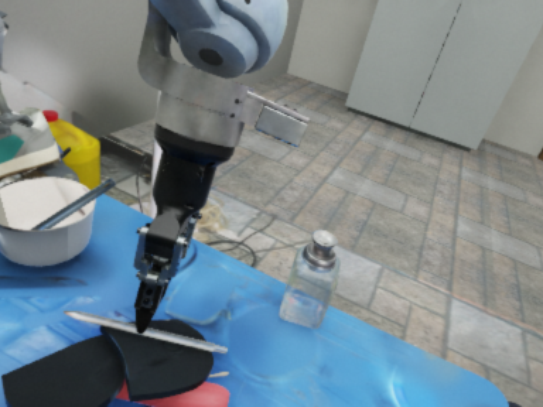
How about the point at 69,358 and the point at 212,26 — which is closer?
the point at 212,26

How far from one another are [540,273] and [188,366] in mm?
1654

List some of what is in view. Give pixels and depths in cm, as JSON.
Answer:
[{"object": "slender silver-grey rod", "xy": [102, 320], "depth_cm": 40.2}, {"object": "transparent grey pen", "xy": [99, 192], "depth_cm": 49.3}, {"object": "clear dispenser bottle", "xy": [297, 300], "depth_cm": 46.1}]

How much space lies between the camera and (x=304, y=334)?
47.6 centimetres

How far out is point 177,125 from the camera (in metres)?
0.324

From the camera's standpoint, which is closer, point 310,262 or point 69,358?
point 69,358

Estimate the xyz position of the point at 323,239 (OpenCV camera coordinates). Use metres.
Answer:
(0.057, 0.040, 0.442)

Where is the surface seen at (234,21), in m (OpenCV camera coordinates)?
(-0.027, -0.131, 0.294)

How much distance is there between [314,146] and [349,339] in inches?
67.66

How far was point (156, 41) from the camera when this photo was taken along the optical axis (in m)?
0.324

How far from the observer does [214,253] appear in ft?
1.845

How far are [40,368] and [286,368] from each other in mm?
231

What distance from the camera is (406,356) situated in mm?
478

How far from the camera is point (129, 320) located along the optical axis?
17.57 inches

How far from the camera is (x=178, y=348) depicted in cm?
40.5

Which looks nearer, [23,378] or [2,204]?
[23,378]

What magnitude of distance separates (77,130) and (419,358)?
3.601ft

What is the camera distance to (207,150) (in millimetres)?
332
